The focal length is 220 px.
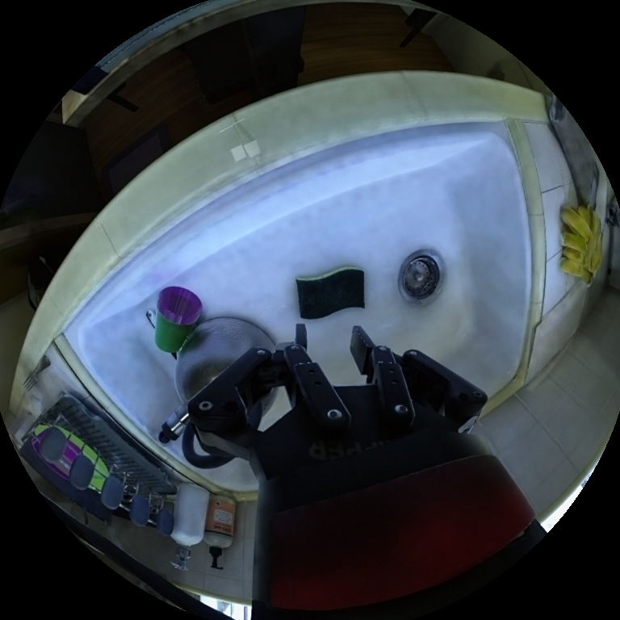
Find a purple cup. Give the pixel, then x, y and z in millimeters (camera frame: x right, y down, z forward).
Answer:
(188, 306), at (-219, -7, 365)

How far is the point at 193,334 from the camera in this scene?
33.7 cm

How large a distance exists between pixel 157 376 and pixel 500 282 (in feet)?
2.235

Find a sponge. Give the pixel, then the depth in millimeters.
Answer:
(316,300), 369 millimeters

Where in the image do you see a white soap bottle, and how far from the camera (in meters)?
[186,495], 0.300 meters

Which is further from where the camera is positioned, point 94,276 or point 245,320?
point 245,320

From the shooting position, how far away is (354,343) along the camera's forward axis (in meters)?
0.162

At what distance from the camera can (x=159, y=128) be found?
0.714 metres

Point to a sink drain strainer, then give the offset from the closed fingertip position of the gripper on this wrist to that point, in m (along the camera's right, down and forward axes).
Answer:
[421, 276], offset (0.203, -0.086, 0.228)

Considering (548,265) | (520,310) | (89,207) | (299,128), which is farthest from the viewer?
(89,207)

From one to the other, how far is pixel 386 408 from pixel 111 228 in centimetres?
25.0

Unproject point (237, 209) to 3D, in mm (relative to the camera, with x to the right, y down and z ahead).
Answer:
(-66, -91, 183)

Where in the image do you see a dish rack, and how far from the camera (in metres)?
(132, 468), 0.271 metres

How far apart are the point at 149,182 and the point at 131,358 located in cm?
33.1

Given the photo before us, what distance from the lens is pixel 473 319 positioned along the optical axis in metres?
0.427

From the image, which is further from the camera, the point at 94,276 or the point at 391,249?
the point at 391,249

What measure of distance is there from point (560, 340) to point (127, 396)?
2.984 ft

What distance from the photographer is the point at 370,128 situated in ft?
0.461

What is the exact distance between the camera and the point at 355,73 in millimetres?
694

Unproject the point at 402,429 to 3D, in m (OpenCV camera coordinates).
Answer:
(0.033, 0.043, 0.069)

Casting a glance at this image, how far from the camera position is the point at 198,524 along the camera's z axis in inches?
10.03

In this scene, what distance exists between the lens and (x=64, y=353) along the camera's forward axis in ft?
0.649
